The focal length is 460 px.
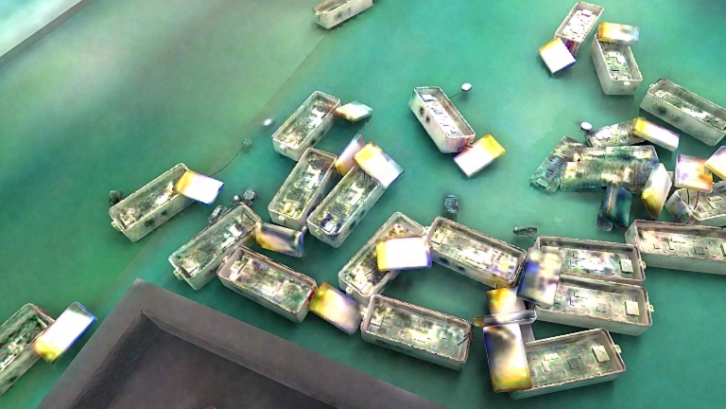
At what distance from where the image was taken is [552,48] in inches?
14.82

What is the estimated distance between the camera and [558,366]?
232mm

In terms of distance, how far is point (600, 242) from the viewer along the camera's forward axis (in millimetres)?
266

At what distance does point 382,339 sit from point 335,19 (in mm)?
308

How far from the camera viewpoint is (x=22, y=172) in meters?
0.349

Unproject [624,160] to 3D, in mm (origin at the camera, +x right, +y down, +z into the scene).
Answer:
(168, -28, 297)

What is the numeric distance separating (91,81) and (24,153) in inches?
3.45

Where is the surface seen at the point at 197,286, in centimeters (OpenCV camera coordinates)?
(-9.8, 4.8, 27.4)

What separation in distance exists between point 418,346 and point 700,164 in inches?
8.48

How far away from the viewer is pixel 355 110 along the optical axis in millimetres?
343

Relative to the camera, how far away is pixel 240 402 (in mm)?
198

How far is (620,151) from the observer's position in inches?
12.49

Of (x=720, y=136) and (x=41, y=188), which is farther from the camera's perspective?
(x=41, y=188)

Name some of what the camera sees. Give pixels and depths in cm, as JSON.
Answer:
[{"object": "open casing", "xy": [461, 245], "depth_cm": 27.6}, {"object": "open electronic assembly", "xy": [364, 270], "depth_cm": 27.1}]

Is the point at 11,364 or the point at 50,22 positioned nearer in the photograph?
the point at 11,364

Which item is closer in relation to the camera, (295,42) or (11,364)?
(11,364)

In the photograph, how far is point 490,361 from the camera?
0.739 ft

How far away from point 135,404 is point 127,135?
0.775 feet
